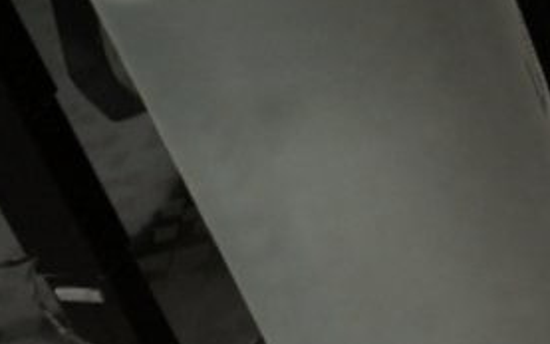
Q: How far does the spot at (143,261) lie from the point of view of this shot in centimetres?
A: 219 centimeters.
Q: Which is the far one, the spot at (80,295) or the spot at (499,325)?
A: That would be the spot at (80,295).
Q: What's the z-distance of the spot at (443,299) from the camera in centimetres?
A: That's 25 centimeters.
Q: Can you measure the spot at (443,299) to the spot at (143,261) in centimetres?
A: roughly 195 centimeters
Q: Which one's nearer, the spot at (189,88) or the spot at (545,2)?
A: Pretty sure it's the spot at (189,88).
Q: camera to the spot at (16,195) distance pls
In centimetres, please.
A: The spot at (16,195) sits about 134 centimeters away.
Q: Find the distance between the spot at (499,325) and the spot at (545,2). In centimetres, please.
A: It's about 179 centimeters.
